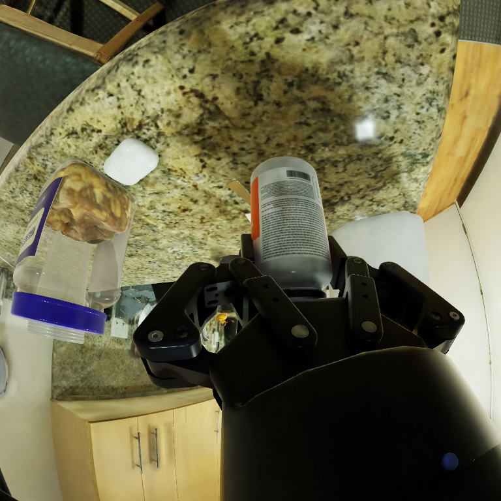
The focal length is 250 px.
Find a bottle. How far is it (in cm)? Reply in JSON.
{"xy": [296, 205], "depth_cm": 14.5}
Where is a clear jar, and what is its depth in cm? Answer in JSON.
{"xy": [84, 222], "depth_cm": 21.6}
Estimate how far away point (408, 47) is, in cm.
11.6
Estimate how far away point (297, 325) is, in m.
0.081
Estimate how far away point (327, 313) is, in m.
0.096
